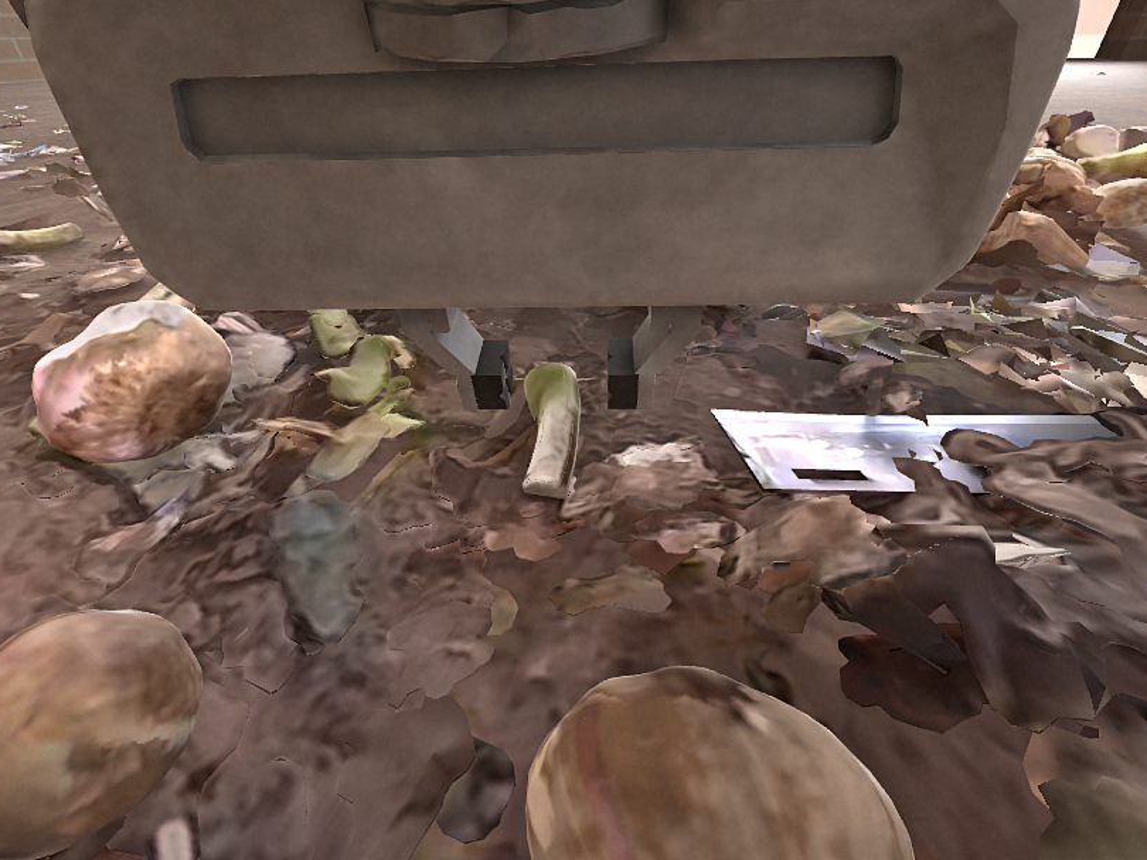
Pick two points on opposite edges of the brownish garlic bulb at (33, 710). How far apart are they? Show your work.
Physical size: about 3.8 cm
Endpoints: (25, 629), (49, 854)
Apparent size = sqrt((49 - 25)^2 + (854 - 629)^2) = 226 px
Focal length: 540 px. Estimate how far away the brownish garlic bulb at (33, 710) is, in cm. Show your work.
Depth = focal length * physical size / apparent size = 540 * 3.8 / 226 = 9.1 cm
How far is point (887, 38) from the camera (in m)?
0.09
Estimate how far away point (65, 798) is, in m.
0.09
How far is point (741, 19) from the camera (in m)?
0.09
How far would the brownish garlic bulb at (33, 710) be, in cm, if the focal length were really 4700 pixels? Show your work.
Depth = focal length * physical size / apparent size = 4700 * 3.8 / 226 = 79.0 cm
